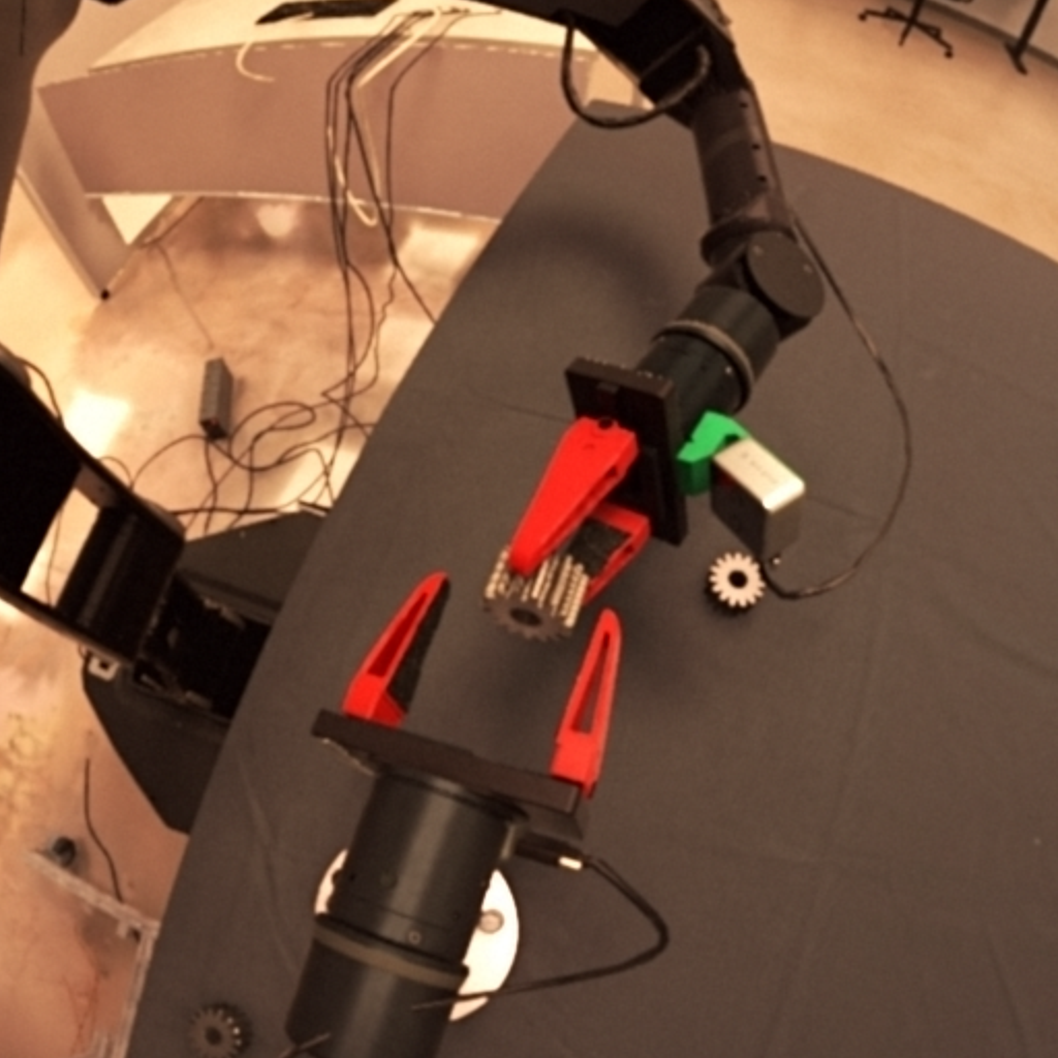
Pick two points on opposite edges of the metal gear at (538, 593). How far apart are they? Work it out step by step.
Actual span ≈ 4.1 cm
Edge pixels: (489, 576), (580, 607)
Span in the image = √((580 - 489)² + (607 - 576)²) = 96 px
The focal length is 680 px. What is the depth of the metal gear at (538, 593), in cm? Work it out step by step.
Depth = focal length × actual span / span in the image = 680 × 4.1 / 96 = 29.0 cm
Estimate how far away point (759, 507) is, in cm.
27.6
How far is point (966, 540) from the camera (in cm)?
53.3
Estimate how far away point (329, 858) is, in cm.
43.4
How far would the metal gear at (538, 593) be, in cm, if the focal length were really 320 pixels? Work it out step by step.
Depth = focal length × actual span / span in the image = 320 × 4.1 / 96 = 13.7 cm
